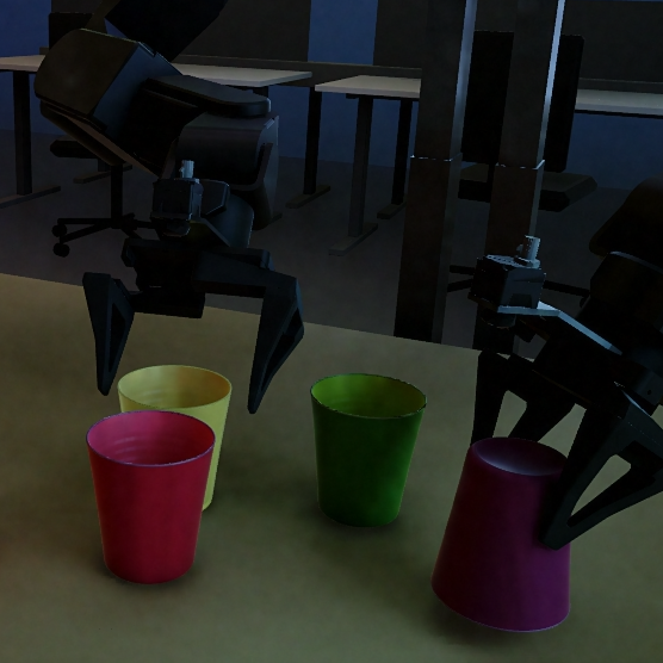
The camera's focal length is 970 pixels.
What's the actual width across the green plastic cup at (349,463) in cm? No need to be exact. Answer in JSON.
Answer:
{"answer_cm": 6}
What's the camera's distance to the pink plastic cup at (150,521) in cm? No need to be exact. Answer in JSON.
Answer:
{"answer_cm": 55}
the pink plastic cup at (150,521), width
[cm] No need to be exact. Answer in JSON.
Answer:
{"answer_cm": 6}
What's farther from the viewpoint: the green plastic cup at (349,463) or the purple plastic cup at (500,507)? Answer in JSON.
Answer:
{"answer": "green plastic cup"}
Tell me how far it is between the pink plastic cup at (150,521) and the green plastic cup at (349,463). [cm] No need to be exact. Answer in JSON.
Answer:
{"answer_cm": 14}
